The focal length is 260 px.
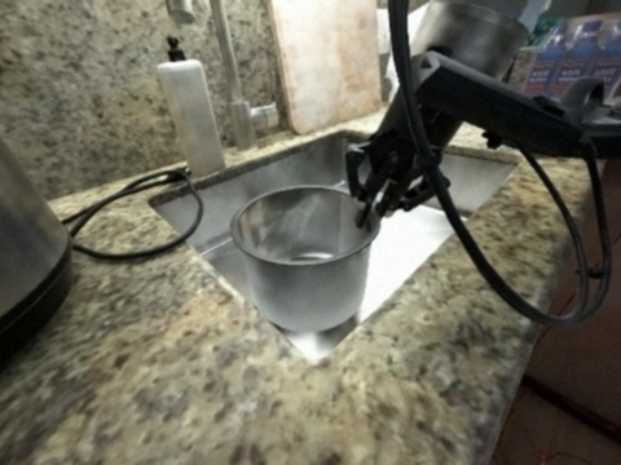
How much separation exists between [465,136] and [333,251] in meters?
0.386

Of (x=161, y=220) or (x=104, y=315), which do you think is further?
(x=161, y=220)

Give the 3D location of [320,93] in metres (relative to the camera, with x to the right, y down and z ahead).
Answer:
(0.019, -0.359, 0.675)

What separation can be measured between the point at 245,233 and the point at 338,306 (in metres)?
0.167

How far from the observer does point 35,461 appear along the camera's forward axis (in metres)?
0.129

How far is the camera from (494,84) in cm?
19.4

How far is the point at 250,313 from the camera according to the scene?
0.683ft

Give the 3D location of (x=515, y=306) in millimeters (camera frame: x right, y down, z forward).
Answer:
(106, 39, 146)

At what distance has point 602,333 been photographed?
0.704m

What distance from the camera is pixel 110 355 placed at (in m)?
0.179

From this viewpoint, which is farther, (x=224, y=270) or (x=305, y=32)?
(x=305, y=32)

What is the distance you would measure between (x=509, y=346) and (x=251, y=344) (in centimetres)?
17.3

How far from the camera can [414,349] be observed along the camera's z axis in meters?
0.181

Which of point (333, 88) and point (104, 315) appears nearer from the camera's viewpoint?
point (104, 315)

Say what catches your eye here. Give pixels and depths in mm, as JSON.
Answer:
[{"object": "black power cord", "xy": [93, 209], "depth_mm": 311}, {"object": "white soap bottle", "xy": [193, 136], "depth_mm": 426}, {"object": "wooden cutting board", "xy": [331, 57], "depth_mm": 675}, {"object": "faucet lever handle", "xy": [272, 110], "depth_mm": 579}]

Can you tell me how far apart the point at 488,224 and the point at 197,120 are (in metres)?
0.442

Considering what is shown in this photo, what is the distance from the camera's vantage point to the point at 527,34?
0.222 m

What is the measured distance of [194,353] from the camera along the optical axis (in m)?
0.180
